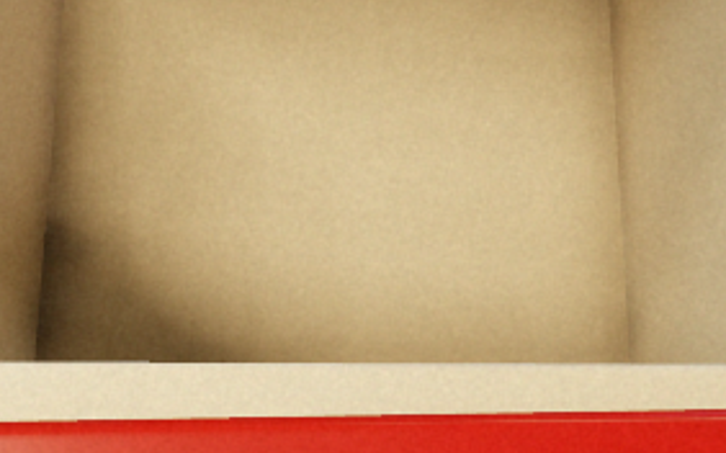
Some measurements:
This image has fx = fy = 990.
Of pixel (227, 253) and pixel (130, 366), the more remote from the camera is pixel (227, 253).
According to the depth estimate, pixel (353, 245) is 176 millimetres from the camera.
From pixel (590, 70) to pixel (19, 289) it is 108 millimetres.
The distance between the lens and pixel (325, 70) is 184 millimetres.
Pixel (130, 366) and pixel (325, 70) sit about 105 millimetres from each other.
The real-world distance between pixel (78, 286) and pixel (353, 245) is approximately 49 millimetres.
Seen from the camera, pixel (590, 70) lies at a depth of 183 millimetres.
